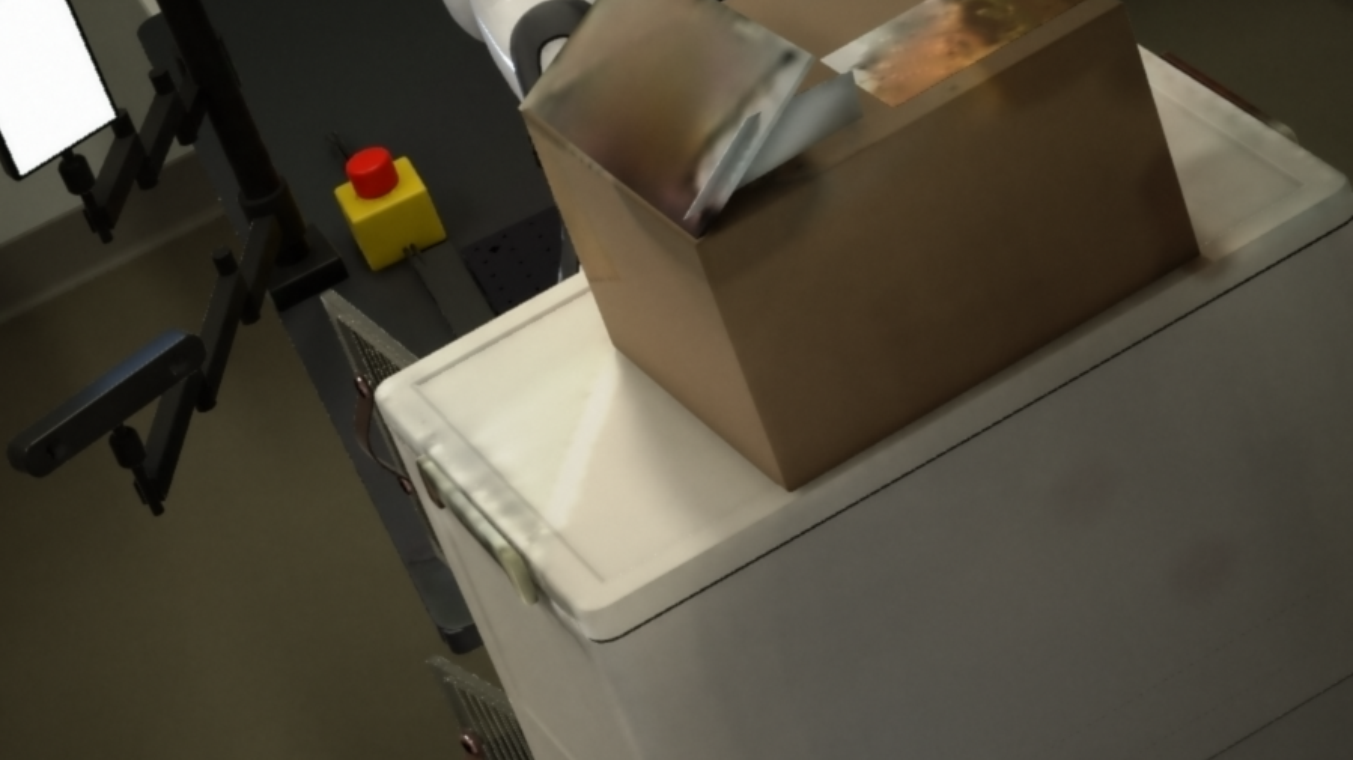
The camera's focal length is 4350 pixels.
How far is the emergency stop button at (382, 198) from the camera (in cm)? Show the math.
Actual span ~ 9.0 cm
Edge pixels: (361, 152), (406, 248)
Apparent span = sqrt((406 - 361)**2 + (248 - 152)**2) = 106 px
Distance from the camera = focal length * actual span / apparent span = 4350 * 9.0 / 106 = 369.3 cm
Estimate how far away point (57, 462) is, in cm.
325.2
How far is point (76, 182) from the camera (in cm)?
339.2
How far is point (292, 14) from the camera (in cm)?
417.4
